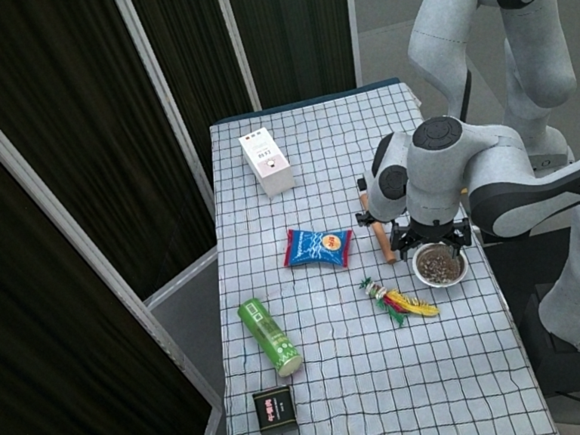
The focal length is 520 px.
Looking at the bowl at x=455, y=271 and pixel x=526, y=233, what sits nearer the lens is the bowl at x=455, y=271.
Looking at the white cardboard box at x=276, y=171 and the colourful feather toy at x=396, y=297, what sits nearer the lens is the colourful feather toy.
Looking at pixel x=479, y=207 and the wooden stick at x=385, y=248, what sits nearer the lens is pixel x=479, y=207.
